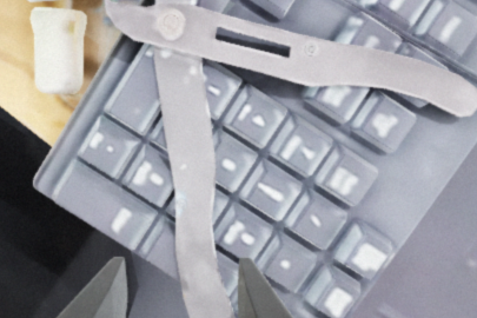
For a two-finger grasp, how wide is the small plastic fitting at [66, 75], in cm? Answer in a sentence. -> The small plastic fitting at [66, 75] has a width of 1.7 centimetres.
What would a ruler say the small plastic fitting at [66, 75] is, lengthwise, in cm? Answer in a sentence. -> The length of the small plastic fitting at [66, 75] is about 3.1 centimetres.
